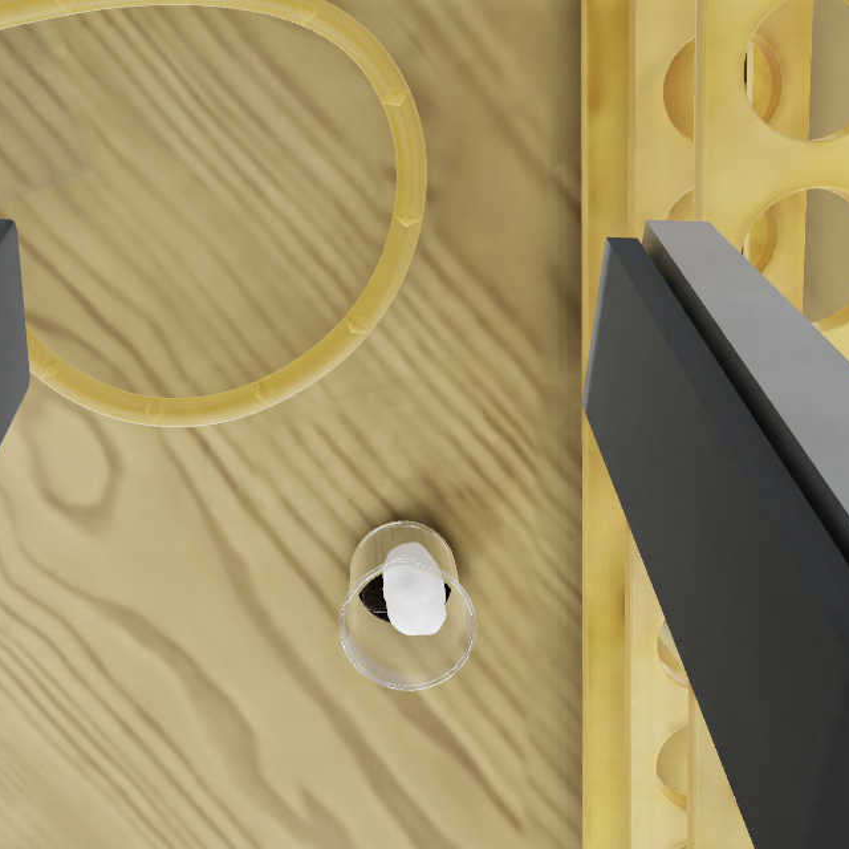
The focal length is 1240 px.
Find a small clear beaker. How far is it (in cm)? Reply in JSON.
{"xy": [417, 543], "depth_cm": 36.8}
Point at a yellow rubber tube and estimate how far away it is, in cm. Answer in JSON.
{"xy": [397, 106], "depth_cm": 35.6}
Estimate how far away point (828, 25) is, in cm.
35.2
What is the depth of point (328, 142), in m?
0.37
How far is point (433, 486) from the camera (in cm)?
38.9
